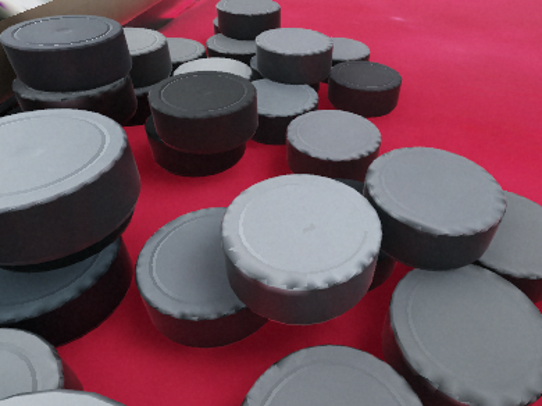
the round grey cap at <314, 242> camera depth:
3in
